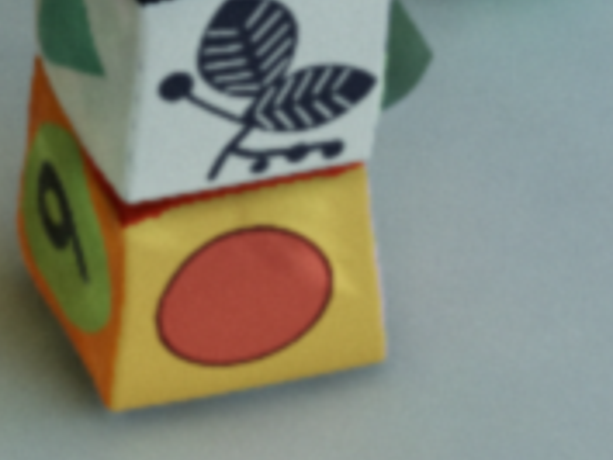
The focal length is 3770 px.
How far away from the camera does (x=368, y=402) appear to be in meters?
1.12

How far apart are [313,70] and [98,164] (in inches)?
2.63

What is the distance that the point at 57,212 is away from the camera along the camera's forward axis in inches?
43.56

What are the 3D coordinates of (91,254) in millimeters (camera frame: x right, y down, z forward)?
(-62, 7, 1086)

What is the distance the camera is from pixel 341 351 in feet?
3.69

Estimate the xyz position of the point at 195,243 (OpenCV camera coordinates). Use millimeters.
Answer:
(-31, 4, 1071)

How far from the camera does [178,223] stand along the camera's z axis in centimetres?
106.5

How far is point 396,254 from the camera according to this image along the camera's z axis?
117.3 cm

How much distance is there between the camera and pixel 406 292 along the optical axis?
1161 millimetres

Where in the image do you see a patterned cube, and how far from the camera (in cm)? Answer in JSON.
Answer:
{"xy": [337, 29], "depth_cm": 103.5}

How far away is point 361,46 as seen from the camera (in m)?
1.04

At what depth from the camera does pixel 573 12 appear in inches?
49.96
